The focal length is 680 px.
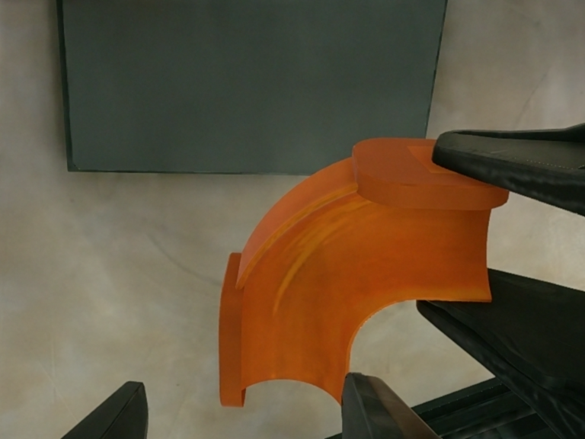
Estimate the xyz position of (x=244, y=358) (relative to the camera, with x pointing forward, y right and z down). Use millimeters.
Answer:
(174, -12, 36)

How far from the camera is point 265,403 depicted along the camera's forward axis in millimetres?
303

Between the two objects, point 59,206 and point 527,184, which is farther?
point 59,206

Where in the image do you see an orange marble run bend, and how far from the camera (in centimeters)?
(309, 299), 17.1 centimeters

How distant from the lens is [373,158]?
0.155 meters

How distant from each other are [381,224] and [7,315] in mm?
172

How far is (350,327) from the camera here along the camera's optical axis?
0.164m

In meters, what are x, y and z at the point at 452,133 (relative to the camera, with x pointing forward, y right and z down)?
(0.157, 0.037, -0.020)

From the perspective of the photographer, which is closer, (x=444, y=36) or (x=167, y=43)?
(x=167, y=43)

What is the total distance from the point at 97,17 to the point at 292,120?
0.071m

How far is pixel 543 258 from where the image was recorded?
0.292 m

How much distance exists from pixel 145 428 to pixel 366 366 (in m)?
0.172

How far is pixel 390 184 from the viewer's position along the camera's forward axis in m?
0.141

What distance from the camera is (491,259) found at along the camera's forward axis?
0.945 ft

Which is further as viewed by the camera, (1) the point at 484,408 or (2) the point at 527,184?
(1) the point at 484,408

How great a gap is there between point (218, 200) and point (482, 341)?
5.19 inches

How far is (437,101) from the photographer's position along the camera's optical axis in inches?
10.04

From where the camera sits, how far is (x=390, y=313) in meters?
0.292
